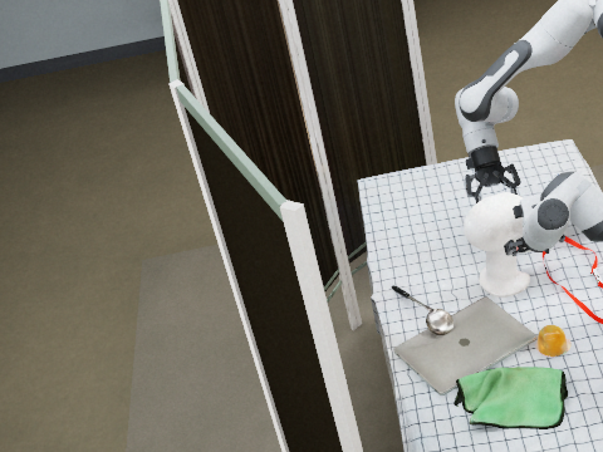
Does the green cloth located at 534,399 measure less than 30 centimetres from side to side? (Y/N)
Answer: Y
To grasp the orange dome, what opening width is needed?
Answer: That'd be about 8 centimetres.
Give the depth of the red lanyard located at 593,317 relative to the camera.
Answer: Looks like 266 centimetres.
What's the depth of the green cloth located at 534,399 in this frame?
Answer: I'd say 244 centimetres.
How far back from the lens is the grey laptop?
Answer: Roughly 261 centimetres from the viewpoint.
